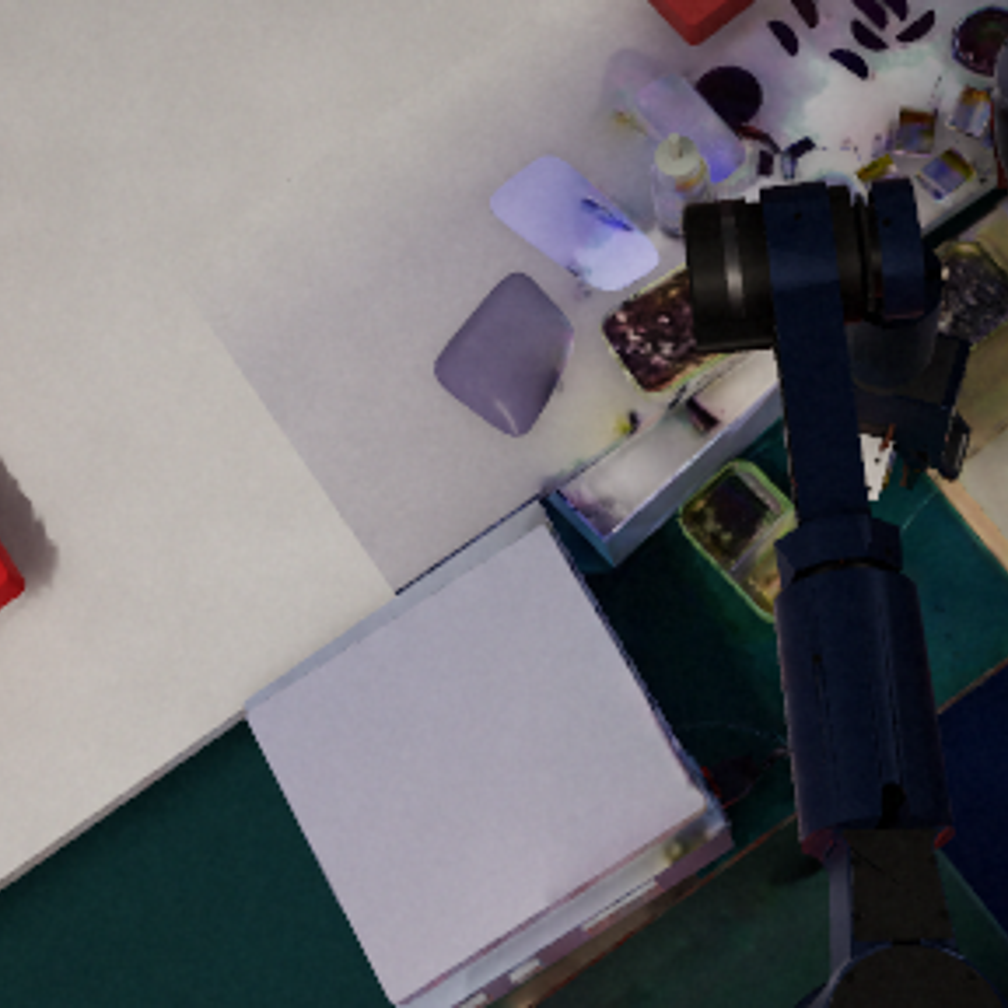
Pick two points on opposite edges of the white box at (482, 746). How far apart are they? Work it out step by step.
Real size ≈ 22.5 cm
Opposite edges: (386, 602), (605, 930)
Size in the image = √((605 - 386)² + (930 - 602)²) = 394 px
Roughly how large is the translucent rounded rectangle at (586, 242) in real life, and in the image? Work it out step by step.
Real size ≈ 10.0 cm
Opposite edges: (518, 173), (627, 283)
Size in the image = √((627 - 518)² + (283 - 173)²) = 155 px
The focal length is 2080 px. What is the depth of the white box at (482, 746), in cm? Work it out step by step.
Distance = focal length · real size / size in the image = 2080 · 22.5 / 394 = 118.8 cm
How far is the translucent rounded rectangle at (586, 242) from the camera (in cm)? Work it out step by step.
Distance = focal length · real size / size in the image = 2080 · 10.0 / 155 = 134.2 cm
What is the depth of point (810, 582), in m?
0.839
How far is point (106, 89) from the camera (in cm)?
135.0
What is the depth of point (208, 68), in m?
1.343
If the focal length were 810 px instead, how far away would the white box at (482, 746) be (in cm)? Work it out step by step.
Distance = focal length · real size / size in the image = 810 · 22.5 / 394 = 46.3 cm
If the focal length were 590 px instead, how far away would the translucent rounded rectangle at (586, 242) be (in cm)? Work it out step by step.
Distance = focal length · real size / size in the image = 590 · 10.0 / 155 = 38.1 cm
